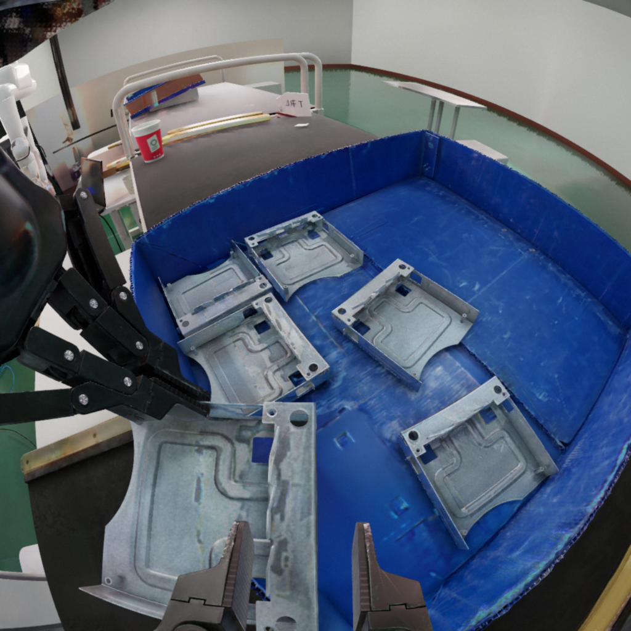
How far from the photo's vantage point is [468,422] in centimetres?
24.9

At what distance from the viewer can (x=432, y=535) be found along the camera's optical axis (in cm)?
19.4

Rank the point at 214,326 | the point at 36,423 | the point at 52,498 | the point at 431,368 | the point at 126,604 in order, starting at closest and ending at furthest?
the point at 126,604 → the point at 431,368 → the point at 214,326 → the point at 52,498 → the point at 36,423

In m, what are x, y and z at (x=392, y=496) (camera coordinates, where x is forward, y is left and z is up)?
(0.218, -0.062, -0.148)

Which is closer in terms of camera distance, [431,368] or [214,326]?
[431,368]

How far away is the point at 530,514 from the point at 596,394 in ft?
0.549

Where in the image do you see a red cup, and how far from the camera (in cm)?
(151,130), 65.0 cm

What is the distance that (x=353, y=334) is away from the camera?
1.038 ft

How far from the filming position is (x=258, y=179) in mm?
372

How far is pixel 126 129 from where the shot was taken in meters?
0.707

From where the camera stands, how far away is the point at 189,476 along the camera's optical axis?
136mm

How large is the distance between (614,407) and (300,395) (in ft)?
1.029

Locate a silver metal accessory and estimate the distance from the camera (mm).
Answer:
(333, 256), 394 mm

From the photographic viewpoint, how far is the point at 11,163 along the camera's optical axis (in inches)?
2.62

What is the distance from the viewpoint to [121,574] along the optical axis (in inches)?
3.80

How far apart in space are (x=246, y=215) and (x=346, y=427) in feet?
0.954

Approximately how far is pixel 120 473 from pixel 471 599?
0.520 meters

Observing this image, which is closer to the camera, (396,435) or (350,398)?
(396,435)

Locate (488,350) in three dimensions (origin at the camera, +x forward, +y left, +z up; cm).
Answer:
(29.0, -18.2, -3.7)
